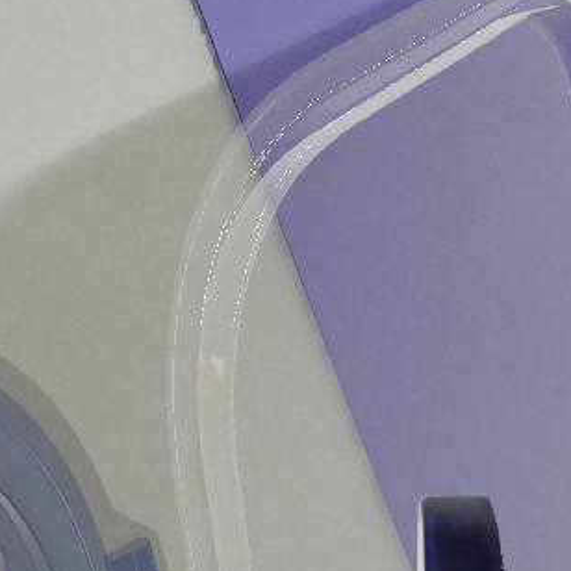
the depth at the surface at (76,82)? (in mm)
258 millimeters

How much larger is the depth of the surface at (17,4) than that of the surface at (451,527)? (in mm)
96 millimeters

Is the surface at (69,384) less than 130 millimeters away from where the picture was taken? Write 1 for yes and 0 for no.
0

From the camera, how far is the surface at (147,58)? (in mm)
264 millimeters

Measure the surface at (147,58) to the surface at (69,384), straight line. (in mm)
55 millimeters

